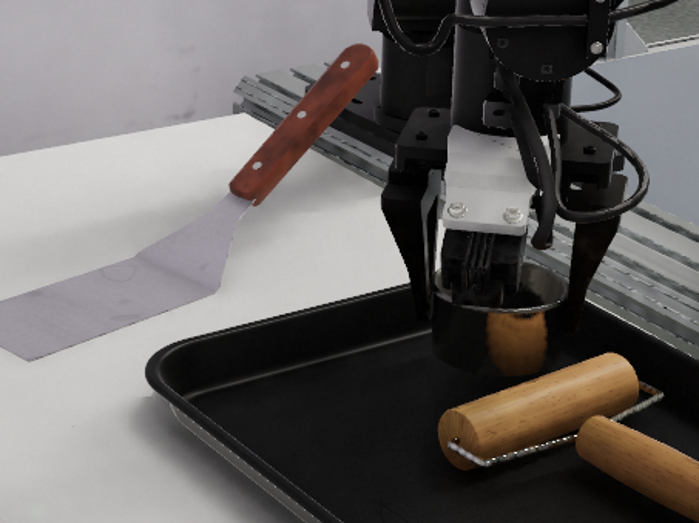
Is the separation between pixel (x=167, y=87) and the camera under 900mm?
No.
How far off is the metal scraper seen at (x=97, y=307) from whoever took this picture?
Roughly 1062mm from the viewpoint.
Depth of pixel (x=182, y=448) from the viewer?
About 922mm.
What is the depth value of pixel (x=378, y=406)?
Approximately 965mm.
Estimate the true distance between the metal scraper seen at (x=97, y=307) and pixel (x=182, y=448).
I'd say 164mm.
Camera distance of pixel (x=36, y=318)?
Pixel (x=36, y=318) sits about 1046mm away.
